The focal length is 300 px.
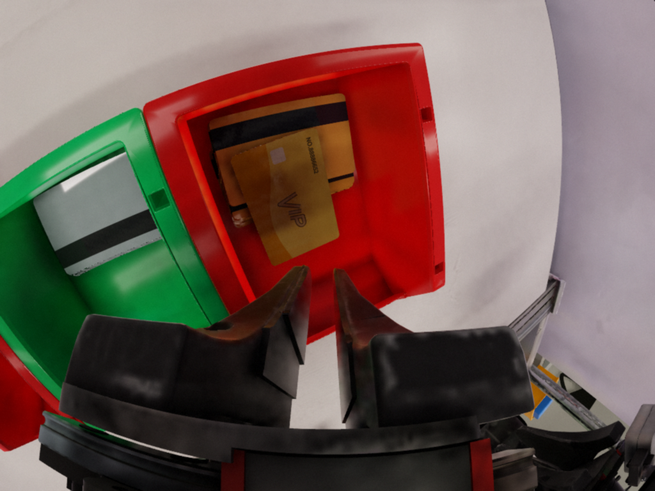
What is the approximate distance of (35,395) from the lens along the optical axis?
0.507 feet

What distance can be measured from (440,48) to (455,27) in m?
0.032

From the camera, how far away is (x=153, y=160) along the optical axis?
3.56 inches

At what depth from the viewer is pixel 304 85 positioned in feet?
0.560

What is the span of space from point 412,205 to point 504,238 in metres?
0.235

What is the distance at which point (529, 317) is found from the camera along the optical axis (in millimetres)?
470

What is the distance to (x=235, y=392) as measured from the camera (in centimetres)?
5.2

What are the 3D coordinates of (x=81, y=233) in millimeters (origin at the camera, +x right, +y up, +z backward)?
(-146, 7, -136)

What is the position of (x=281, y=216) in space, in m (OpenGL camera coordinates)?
(-0.030, 0.019, -0.191)

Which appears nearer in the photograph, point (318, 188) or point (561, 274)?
point (318, 188)

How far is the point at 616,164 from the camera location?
0.939 feet

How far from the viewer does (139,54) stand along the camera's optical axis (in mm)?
125

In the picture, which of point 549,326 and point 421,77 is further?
point 549,326

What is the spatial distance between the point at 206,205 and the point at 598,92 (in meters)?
0.505

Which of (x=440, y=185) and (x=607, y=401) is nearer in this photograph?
(x=440, y=185)

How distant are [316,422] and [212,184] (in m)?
0.295

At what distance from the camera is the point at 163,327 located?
0.036 m
